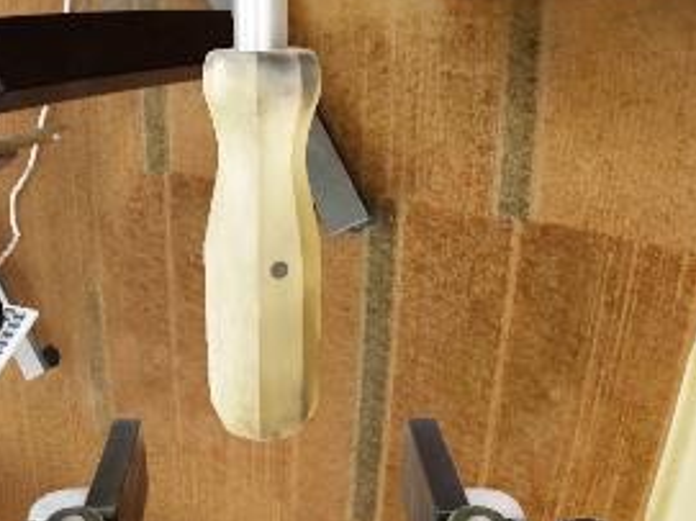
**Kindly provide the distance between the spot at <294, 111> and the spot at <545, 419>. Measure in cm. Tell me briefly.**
Around 97.2 centimeters, point to point.

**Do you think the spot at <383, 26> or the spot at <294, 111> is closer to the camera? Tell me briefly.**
Closer: the spot at <294, 111>

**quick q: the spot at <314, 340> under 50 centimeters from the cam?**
Yes.

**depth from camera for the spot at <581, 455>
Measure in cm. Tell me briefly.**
Maybe 107.7 centimeters.

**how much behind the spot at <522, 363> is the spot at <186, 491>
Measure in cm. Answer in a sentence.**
The spot at <186, 491> sits 35.0 centimeters further back.

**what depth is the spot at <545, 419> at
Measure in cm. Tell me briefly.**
108.6 centimeters, roughly.

